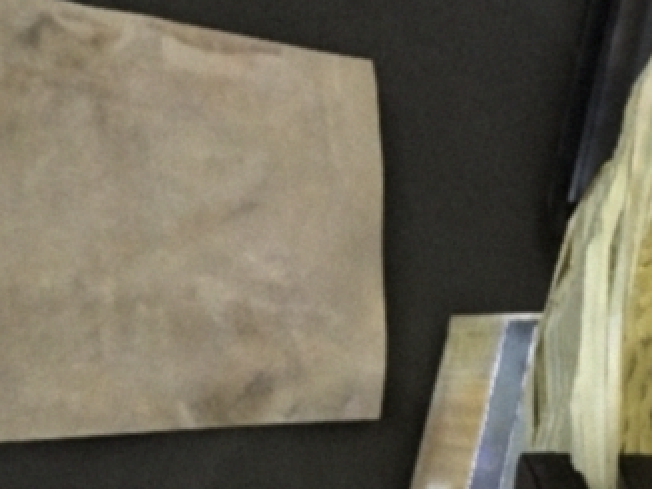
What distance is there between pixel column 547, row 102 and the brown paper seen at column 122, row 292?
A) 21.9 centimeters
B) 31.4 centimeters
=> A) 21.9 centimeters
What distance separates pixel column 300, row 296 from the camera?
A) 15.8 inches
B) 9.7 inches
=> A) 15.8 inches
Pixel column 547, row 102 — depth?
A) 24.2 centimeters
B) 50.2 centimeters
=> B) 50.2 centimeters
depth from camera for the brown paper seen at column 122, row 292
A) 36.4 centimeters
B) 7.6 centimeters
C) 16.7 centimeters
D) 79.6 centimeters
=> A) 36.4 centimeters
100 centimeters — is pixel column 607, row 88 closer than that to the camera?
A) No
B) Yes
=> B) Yes
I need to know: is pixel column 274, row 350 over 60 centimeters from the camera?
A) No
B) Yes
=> A) No
